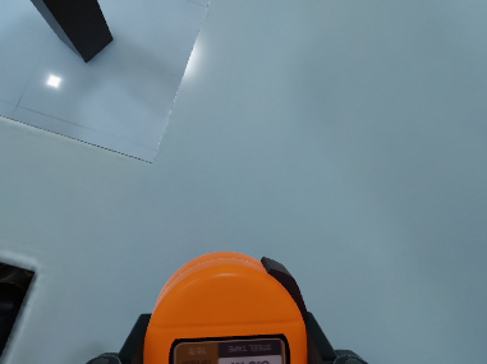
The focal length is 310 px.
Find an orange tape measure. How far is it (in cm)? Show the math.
Position in the image: (249, 305)
Opposite edges: (144, 349), (306, 344)
Apparent size = √((306 − 144)² + (349 − 344)²) = 162 px
Real size ≈ 6.3 cm
Depth = focal length × real size ÷ apparent size = 310 × 6.3 ÷ 162 = 12.1 cm
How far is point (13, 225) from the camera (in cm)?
23.5
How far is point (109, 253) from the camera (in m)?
0.24
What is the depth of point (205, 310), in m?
0.12
